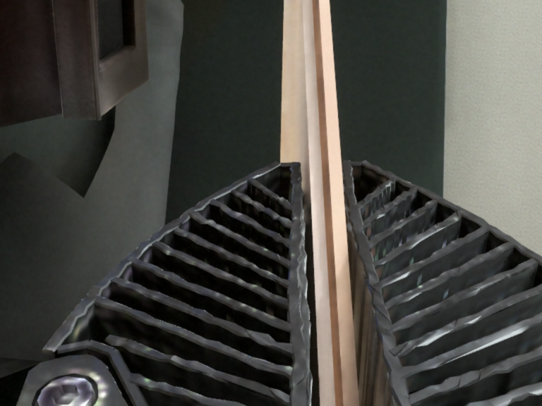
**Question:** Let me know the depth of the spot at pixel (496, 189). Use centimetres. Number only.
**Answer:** 186.0

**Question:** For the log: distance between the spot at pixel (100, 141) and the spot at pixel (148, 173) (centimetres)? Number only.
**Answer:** 21.0

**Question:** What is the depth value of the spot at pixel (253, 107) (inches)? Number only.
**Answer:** 66.8

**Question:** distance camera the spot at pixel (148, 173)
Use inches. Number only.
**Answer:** 55.5

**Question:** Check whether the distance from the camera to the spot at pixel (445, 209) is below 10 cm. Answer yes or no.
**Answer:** Yes.

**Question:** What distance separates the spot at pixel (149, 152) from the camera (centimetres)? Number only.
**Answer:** 140.8

